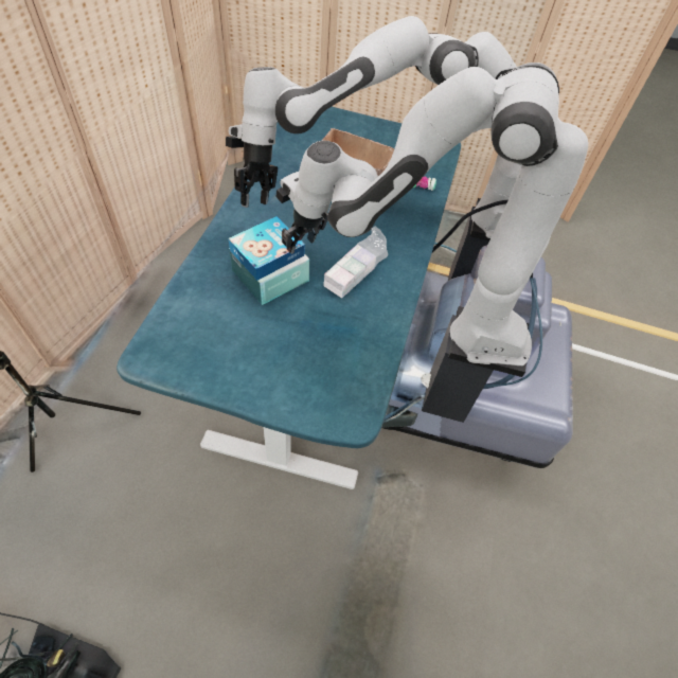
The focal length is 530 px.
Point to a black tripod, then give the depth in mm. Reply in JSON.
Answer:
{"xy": [34, 394], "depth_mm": 1802}

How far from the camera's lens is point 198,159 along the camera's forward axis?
2.466 meters

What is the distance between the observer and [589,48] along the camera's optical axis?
7.155ft

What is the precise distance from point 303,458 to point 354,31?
1844 mm

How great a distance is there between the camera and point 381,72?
129.9 centimetres

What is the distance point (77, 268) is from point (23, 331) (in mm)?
316

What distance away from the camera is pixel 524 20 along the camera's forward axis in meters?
2.106

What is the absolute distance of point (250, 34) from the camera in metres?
2.449

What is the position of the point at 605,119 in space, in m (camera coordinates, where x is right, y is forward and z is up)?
(1.237, 2.471, 1.021)

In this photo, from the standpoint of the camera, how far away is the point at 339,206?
112.5cm

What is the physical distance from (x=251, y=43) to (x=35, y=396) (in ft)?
5.977

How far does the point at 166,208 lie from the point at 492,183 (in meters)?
1.508

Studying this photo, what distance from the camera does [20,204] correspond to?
1.754m

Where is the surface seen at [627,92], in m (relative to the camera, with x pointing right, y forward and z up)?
(1.278, 2.355, 1.090)

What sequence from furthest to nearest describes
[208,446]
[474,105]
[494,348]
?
[208,446], [494,348], [474,105]

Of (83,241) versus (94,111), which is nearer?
(94,111)

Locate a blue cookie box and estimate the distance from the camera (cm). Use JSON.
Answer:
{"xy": [253, 247], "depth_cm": 144.6}

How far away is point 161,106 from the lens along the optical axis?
6.998 feet

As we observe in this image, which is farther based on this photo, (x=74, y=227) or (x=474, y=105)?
(x=74, y=227)
